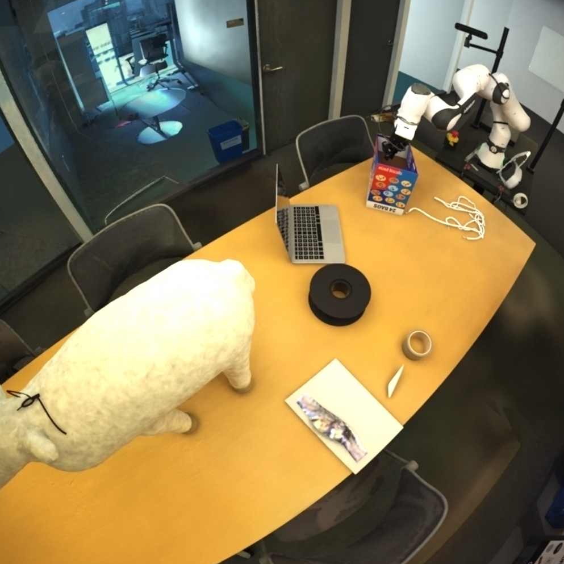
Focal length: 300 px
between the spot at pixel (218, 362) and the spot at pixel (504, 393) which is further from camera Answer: the spot at pixel (504, 393)
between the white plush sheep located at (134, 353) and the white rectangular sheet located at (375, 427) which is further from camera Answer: the white rectangular sheet
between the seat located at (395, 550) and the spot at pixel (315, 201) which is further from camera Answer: the spot at pixel (315, 201)
